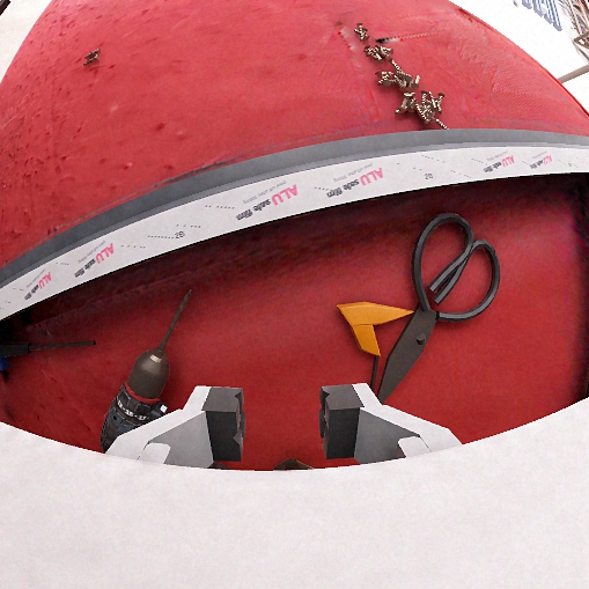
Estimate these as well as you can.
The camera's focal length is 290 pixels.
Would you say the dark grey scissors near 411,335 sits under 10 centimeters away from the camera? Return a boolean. false
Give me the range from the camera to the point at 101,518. 2.3 centimeters from the camera.
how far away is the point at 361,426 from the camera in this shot That's 7.1 centimeters.
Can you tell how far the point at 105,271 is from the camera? Somewhere near 19.3 centimeters.
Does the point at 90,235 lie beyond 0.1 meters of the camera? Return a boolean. true
